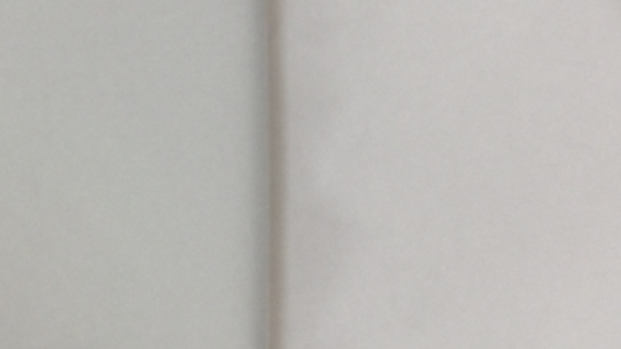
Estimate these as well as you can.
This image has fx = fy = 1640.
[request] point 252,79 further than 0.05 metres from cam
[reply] Yes.
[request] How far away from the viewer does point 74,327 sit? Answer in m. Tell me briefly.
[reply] Roughly 0.116 metres.
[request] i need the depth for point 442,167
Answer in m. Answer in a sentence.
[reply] It's about 0.109 metres away.
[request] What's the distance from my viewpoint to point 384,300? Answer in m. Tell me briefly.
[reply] Close to 0.112 metres.
